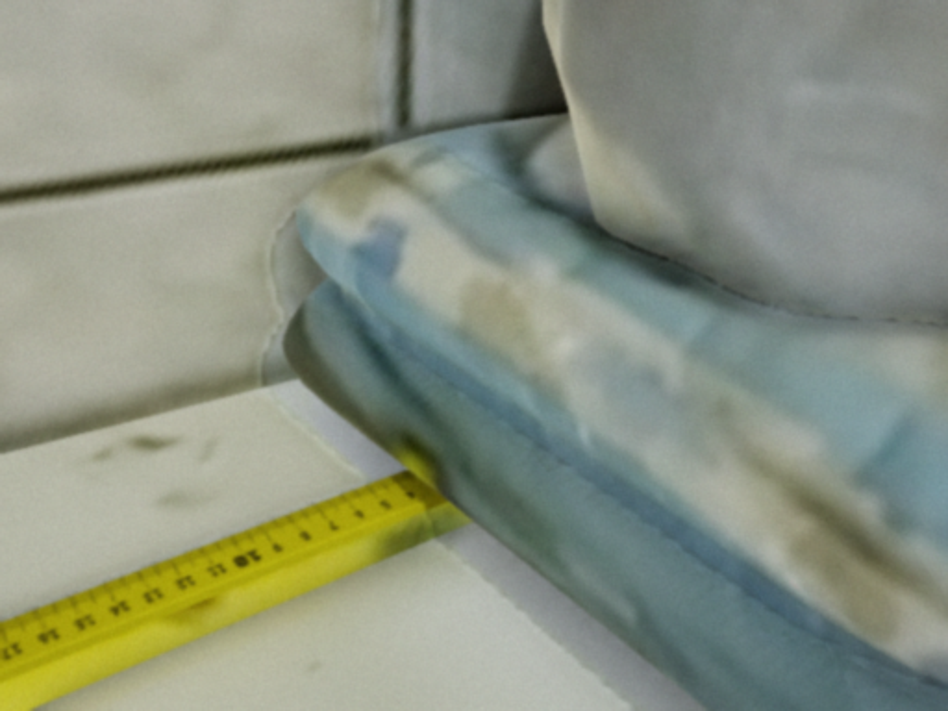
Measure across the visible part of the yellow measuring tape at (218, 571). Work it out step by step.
Actual span ≈ 2.5 cm
Endpoints: (207, 544), (238, 620)
Apparent span = √((238 - 207)² + (620 - 544)²) = 82 px
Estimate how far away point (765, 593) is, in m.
0.257
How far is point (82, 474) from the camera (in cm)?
38.8
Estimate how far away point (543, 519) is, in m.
0.300
